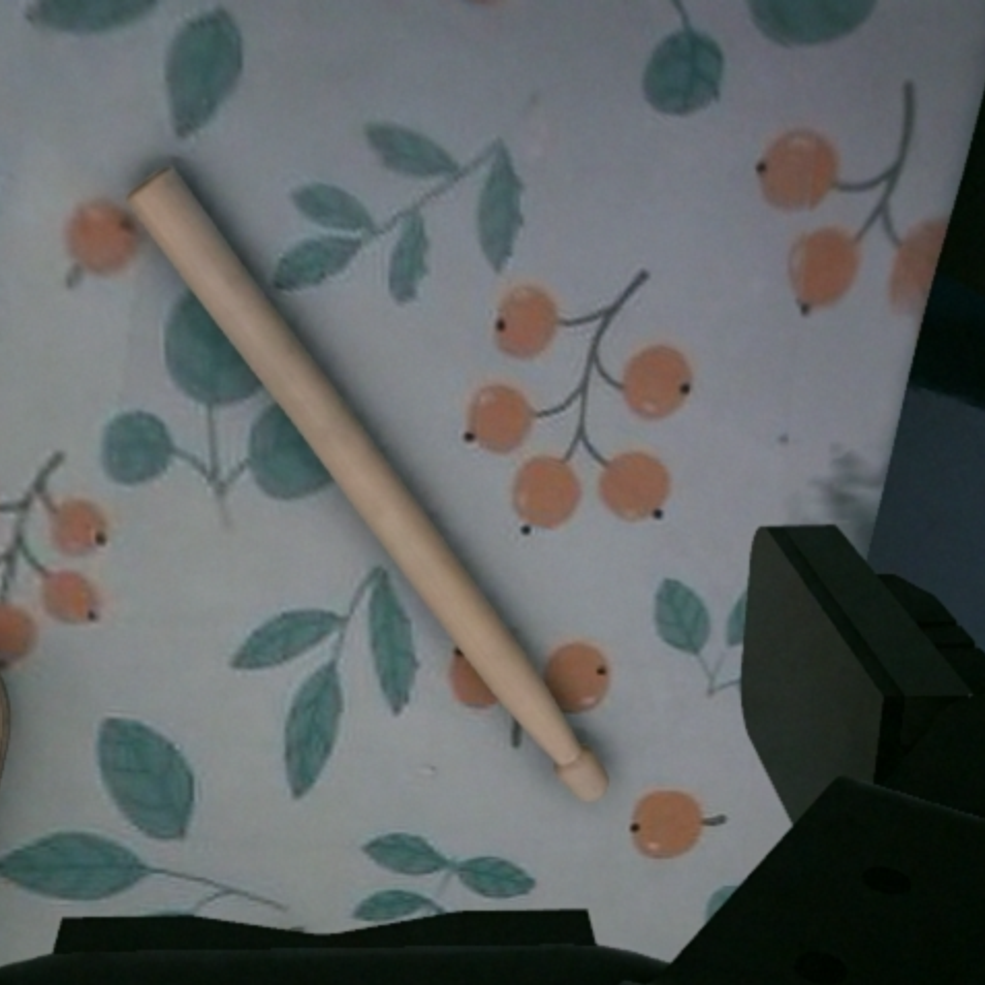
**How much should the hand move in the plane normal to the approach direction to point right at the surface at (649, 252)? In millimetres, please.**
right: 90, down: 27

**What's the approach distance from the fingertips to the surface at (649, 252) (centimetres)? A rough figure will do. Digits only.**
30

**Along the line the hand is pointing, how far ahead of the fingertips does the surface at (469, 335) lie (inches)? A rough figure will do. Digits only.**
12

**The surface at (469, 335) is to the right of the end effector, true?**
Yep

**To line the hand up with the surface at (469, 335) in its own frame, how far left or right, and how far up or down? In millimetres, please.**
right: 39, down: 51

